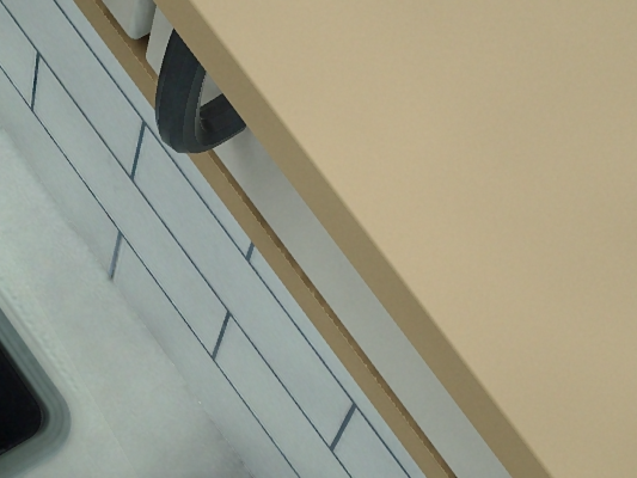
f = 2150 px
How far from the camera would you say pixel column 423, row 73 is? No need to be exact.
10 inches
Pixel column 522, row 324 nearer to the lens than pixel column 265, row 452? (Y/N)
Y
Tell me if pixel column 497, row 431 is beyond 4 inches from the camera. (Y/N)
Y
Please tell me the depth of pixel column 427, row 60 as seen from the camera. No need to be exact.
10 inches
distance from pixel column 332, row 104 to pixel column 265, row 452? No need to be exact.
17 inches
How far is pixel column 544, row 359 from me, looking through this camera? No need to be exact.
9 inches
